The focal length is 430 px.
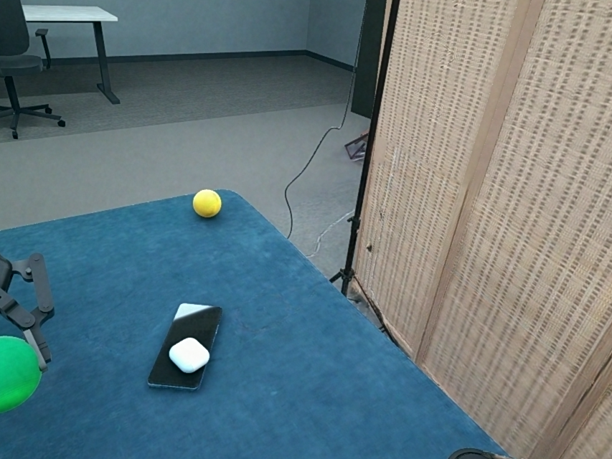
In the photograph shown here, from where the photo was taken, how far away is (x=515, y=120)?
103.9 centimetres

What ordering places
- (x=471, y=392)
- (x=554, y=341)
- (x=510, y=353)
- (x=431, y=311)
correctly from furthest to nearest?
(x=431, y=311)
(x=471, y=392)
(x=510, y=353)
(x=554, y=341)

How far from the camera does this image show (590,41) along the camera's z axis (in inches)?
33.66

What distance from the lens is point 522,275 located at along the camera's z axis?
42.97 inches

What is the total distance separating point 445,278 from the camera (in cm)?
135.8

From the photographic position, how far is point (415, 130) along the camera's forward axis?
4.502 feet

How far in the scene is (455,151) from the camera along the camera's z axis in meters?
1.236

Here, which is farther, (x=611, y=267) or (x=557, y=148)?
(x=557, y=148)

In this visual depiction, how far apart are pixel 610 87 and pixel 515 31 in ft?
0.883

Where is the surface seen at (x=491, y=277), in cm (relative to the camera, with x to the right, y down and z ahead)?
(50.8, 13.1, 118.2)

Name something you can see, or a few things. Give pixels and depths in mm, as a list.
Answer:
- black tripod stand (347, 272): 1386 mm
- white earbud case (196, 356): 609 mm
- yellow ball (209, 198): 950 mm
- green ball (13, 379): 340 mm

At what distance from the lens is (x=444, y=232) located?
133.8 cm

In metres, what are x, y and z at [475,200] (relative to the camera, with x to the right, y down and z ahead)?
(0.467, -0.080, 1.193)

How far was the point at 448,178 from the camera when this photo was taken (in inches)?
50.46

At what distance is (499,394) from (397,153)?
80.6 cm

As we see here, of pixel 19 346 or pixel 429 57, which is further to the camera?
pixel 429 57

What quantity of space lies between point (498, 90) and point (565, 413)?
0.799 metres

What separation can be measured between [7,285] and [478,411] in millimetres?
1330
